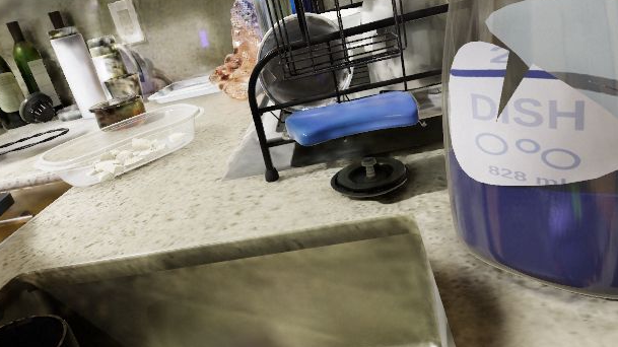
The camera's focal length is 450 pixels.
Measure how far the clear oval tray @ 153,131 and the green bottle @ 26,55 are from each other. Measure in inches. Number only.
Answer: 33.7
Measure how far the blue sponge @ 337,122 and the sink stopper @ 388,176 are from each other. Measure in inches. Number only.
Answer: 3.8
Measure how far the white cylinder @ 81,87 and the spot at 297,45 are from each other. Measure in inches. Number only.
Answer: 34.5
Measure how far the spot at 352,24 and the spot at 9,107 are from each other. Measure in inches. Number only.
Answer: 41.7
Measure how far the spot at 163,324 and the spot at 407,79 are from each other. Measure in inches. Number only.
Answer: 13.9
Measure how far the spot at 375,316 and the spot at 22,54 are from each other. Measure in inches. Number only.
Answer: 49.9
